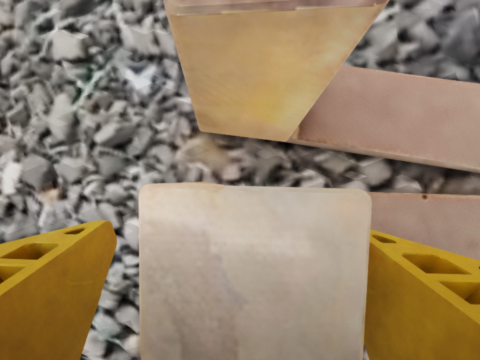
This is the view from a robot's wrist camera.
The point at x=467, y=134 is at a depth of 0.13m.
Taken left-right from the claw, the point at x=467, y=134 is located 0.14m right.
To line the gripper up with the point at x=100, y=161, it needs to move 0.10m left.
